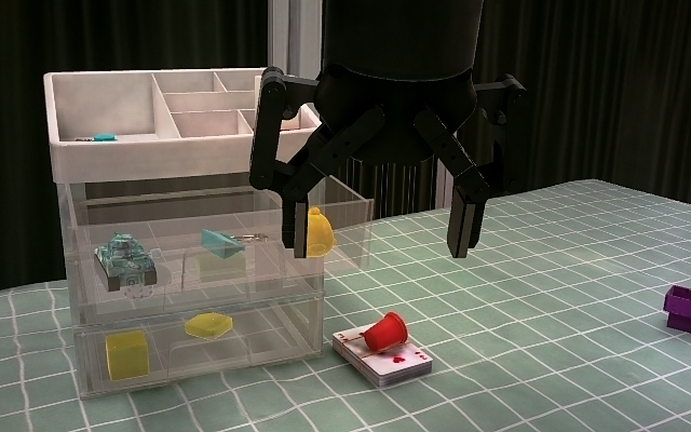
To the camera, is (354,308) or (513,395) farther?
(354,308)

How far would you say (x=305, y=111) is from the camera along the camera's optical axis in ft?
2.01

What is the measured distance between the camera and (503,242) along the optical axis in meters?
0.94

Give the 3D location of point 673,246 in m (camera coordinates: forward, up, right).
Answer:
(0.937, -0.041, 0.436)

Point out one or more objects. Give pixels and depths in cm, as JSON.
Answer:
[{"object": "small red cup", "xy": [394, 324], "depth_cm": 62.5}]

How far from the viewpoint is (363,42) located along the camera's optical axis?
0.32m

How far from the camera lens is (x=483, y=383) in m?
0.59

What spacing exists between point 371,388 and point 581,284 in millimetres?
338

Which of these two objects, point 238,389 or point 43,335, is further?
point 43,335

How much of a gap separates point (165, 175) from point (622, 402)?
1.339 ft

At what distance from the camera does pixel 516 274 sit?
2.740ft

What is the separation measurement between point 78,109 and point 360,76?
0.38m

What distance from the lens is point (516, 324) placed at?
0.71 meters

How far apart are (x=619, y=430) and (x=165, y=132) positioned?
43.8 cm

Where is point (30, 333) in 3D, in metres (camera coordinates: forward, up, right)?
(0.672, -0.112, -0.301)

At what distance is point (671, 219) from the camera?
3.465 ft

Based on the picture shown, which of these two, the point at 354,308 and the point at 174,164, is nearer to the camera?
the point at 174,164

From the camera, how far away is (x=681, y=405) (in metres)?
0.57
